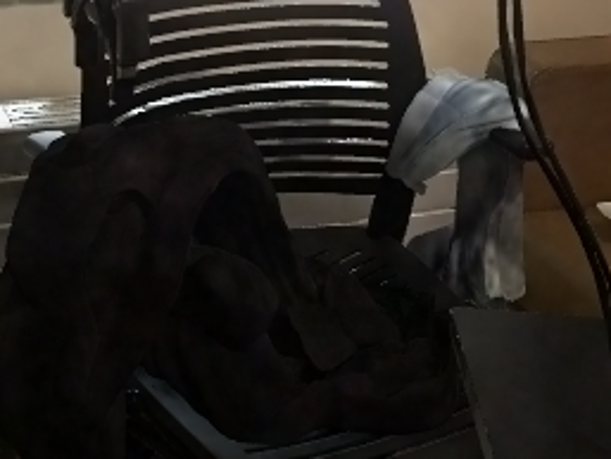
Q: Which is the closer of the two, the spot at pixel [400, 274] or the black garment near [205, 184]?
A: black garment near [205, 184]
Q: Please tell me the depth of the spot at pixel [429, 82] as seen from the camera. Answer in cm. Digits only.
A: 138.8
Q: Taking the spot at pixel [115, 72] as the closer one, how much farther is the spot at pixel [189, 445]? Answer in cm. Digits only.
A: 17.0
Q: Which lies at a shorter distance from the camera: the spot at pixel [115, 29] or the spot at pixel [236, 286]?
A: spot at pixel [115, 29]
